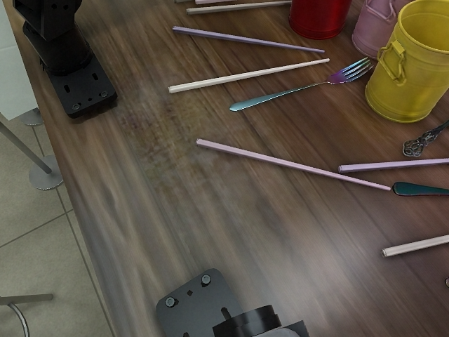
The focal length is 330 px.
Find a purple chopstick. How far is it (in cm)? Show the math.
Position in the image: (238, 38)
Edges: (172, 28), (323, 52)
Size in pixels = sqrt((323 - 172)**2 + (52 - 28)**2) = 153 px
True size ~ 23.5 cm
Depth = focal length * true size / size in pixels = 330 * 23.5 / 153 = 50.7 cm
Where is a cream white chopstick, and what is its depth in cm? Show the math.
Position in the image: (205, 82)
Edges: (169, 90), (329, 58)
Size in pixels = sqrt((329 - 169)**2 + (90 - 58)**2) = 163 px
True size ~ 23.6 cm
Depth = focal length * true size / size in pixels = 330 * 23.6 / 163 = 47.8 cm
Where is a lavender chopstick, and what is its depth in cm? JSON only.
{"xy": [368, 166], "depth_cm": 38.6}
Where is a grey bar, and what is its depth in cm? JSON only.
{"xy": [35, 298], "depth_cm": 95.5}
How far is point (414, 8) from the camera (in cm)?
37.3
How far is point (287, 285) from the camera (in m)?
0.333
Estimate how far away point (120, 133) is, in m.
0.430
